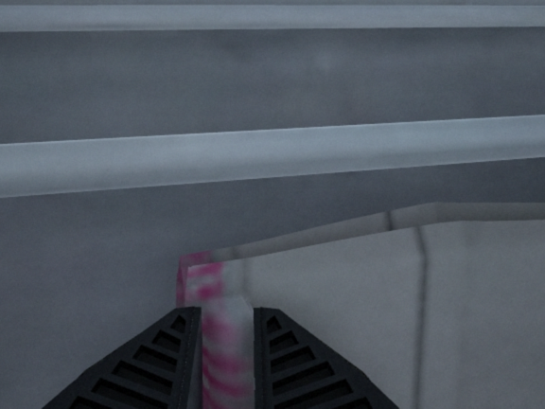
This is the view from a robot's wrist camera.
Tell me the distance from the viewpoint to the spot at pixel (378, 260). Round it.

Approximately 15 cm

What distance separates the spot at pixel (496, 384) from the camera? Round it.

Approximately 17 cm

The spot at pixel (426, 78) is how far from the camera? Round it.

Approximately 20 cm

